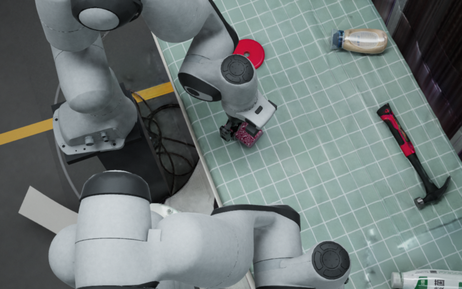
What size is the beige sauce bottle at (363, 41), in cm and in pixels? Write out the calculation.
Physical span ≈ 15.4 cm
Endpoints: (330, 41), (387, 41)
Span in the image = 387 - 330 = 57 px
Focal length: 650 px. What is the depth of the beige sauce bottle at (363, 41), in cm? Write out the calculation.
Depth = focal length · physical span / span in the image = 650 · 15.4 / 57 = 175.6 cm
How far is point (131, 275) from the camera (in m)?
0.887
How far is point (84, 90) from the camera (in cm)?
134.0
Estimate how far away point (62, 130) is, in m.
1.655
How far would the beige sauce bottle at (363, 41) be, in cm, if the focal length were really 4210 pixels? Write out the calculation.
Depth = focal length · physical span / span in the image = 4210 · 15.4 / 57 = 1137.4 cm
